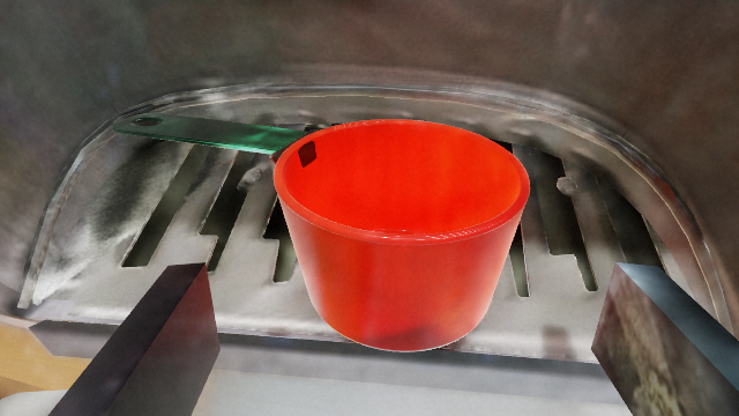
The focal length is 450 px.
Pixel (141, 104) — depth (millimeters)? Approximately 161 millimeters.
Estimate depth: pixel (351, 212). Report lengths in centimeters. That's 13.8 centimeters.
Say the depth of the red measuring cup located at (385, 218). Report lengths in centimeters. Approximately 14.3 centimeters.
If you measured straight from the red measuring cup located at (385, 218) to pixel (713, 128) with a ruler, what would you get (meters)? The distance is about 0.093 meters.
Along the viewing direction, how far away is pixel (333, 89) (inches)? About 6.3 inches from the camera.
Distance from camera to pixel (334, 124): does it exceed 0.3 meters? Nope.
